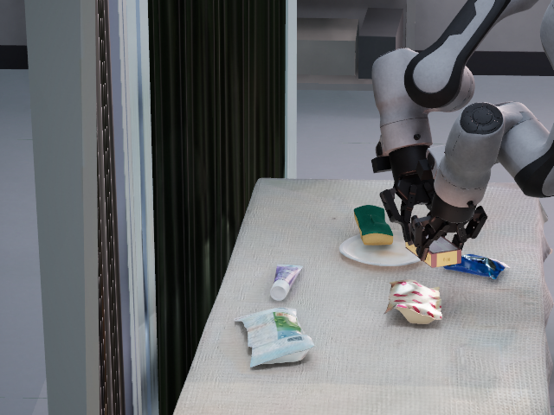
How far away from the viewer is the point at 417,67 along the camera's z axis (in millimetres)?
3525

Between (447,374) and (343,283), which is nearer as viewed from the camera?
(447,374)

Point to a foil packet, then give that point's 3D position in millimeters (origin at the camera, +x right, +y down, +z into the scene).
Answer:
(415,303), at (243, 168, 3580)

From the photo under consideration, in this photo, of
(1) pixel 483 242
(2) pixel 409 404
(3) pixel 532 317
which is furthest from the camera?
(1) pixel 483 242

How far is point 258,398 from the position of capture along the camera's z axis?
3.326 m

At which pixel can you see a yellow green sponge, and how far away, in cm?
(376, 215), 397.4 cm

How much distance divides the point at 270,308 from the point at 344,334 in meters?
0.173

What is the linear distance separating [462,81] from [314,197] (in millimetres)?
709

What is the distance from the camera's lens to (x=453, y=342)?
352.1 centimetres

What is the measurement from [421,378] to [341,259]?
0.533 meters

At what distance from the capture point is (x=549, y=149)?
3336 mm

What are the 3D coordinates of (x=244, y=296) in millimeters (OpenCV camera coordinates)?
(-59, 163, 3710)

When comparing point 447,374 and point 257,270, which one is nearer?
point 447,374

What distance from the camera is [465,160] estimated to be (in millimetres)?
3361

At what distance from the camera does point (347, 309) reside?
12.005 ft

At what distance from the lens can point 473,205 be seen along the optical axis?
3428 millimetres

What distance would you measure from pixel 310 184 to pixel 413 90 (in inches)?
29.88

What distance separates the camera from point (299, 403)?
3.305 m

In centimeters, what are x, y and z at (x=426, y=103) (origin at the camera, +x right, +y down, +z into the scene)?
(25.9, -18.1, 353.3)

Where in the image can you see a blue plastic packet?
(479,264)
